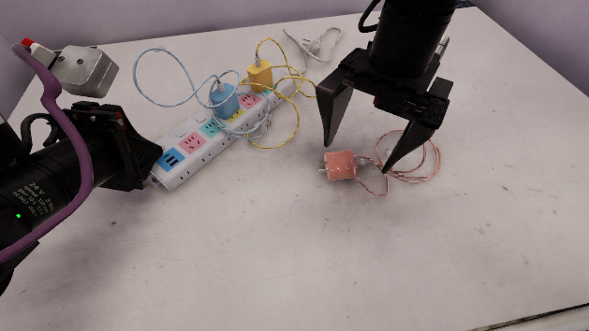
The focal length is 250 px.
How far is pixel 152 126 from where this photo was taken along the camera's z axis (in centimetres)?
46.4

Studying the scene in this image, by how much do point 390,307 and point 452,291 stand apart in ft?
0.26

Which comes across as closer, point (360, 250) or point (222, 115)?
point (360, 250)

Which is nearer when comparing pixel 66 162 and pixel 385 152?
pixel 66 162

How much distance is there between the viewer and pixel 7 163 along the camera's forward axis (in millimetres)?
195

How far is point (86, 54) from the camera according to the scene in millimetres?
235

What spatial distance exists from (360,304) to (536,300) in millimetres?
205

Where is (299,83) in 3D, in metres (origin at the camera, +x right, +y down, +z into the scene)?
(0.010, -0.171, 0.519)

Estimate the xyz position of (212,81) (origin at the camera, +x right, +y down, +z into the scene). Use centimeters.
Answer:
(-17.5, -17.8, 53.1)

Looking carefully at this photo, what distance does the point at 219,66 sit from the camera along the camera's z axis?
0.56 metres

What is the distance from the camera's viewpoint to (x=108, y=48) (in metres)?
0.61

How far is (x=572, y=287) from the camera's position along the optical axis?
301 mm

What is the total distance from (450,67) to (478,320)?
1.559 feet

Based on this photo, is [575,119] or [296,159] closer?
[296,159]

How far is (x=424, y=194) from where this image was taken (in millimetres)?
373

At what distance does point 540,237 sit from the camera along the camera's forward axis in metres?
0.33

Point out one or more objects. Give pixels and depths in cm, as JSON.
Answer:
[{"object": "orange plug", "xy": [342, 167], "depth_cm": 37.1}, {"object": "pink cable", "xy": [435, 148], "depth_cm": 40.4}, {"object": "white power cord", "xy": [302, 46], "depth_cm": 53.5}, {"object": "blue cable", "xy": [158, 49], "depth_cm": 29.8}, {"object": "yellow plug", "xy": [261, 72], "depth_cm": 42.9}, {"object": "white power strip", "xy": [182, 141], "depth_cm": 40.2}]

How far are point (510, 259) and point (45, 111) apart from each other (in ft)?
2.70
